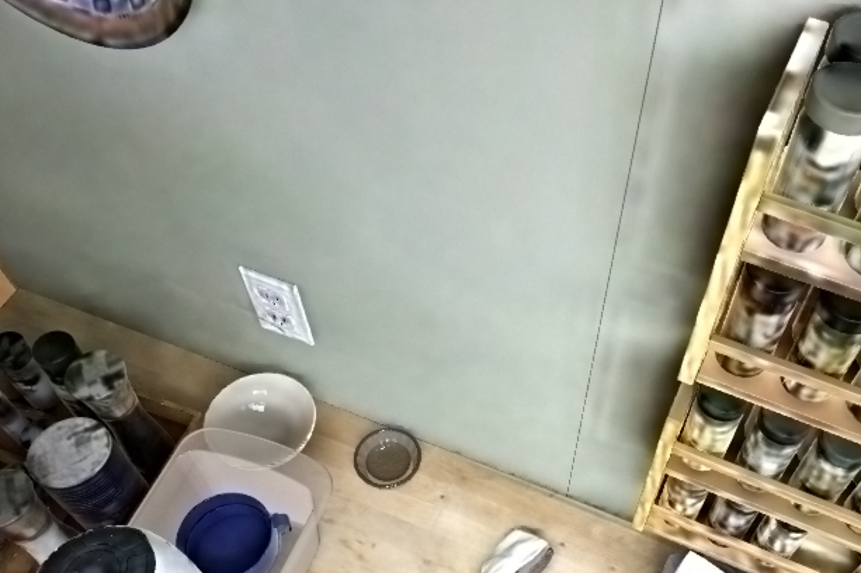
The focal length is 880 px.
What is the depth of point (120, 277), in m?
1.107
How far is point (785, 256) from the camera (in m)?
0.519
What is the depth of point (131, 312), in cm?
118.1
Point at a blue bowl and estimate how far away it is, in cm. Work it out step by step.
Location: (215, 539)
Edge pixels: (185, 515), (272, 563)
Span in pixels = √((272 - 185)² + (563 - 515)²) = 99 px
Actual span ≈ 11.5 cm
Distance from the camera = focal length · actual span / span in pixels = 880 · 11.5 / 99 = 102.2 cm
